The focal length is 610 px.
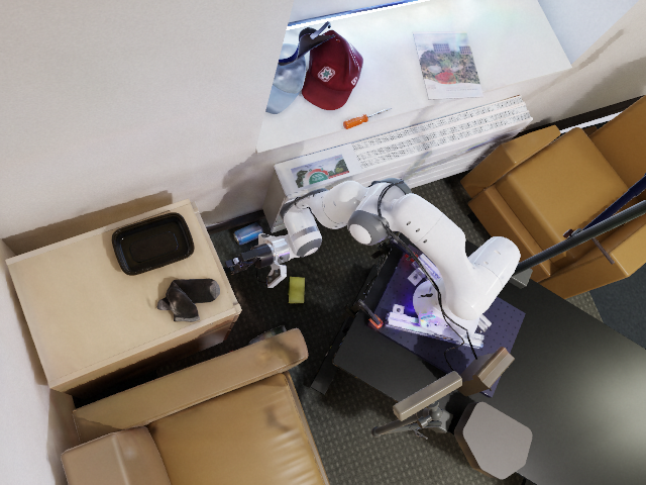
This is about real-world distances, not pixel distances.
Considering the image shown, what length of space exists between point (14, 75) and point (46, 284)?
755 millimetres

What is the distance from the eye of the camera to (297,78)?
2024 mm

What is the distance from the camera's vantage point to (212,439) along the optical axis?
2027mm

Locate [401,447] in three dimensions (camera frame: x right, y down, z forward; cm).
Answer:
(33.0, 86.3, 258.2)

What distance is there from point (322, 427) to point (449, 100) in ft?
4.589

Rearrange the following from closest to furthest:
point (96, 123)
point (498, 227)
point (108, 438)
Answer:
point (96, 123) → point (108, 438) → point (498, 227)

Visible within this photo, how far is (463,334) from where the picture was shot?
1.895m

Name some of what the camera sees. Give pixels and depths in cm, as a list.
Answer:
- black container (132, 244): 184.9 cm
- brown block (490, 370): 169.6 cm
- dark red cap (329, 93): 208.1 cm
- yellow sponge (297, 286): 266.5 cm
- printed paper (458, 68): 224.6 cm

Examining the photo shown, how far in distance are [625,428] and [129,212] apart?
1.811 metres

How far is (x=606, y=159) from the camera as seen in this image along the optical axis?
2730 mm

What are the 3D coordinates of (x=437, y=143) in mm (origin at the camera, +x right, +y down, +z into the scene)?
(438, -376, 2335)

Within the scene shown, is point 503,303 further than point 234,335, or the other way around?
point 234,335

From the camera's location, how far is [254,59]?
1.464m

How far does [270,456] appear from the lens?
6.695ft

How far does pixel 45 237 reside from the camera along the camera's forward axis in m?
2.025

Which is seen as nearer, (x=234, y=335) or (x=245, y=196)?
(x=245, y=196)

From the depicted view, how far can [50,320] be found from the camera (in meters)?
1.739

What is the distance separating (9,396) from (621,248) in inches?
81.25
